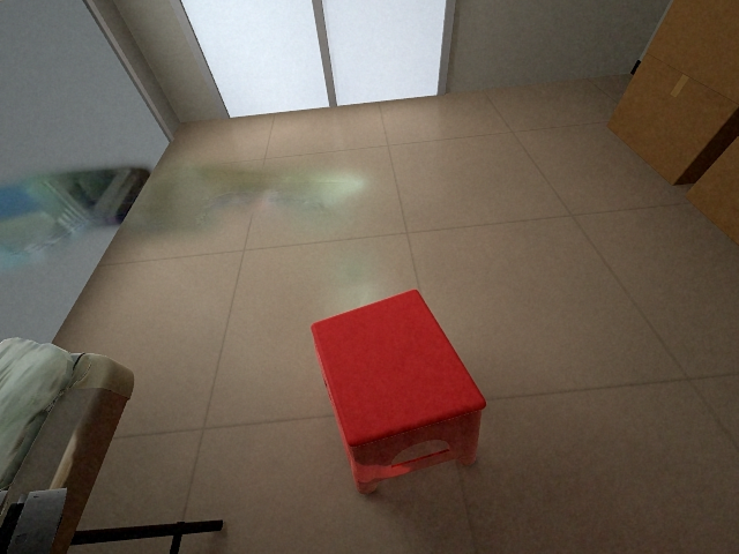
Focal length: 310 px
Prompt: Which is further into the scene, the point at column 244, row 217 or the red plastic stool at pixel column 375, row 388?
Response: The point at column 244, row 217, by depth.

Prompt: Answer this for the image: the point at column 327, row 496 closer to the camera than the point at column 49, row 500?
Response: No

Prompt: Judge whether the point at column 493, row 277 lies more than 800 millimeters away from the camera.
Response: Yes

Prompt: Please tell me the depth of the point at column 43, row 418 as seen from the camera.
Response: It's about 350 millimeters away.

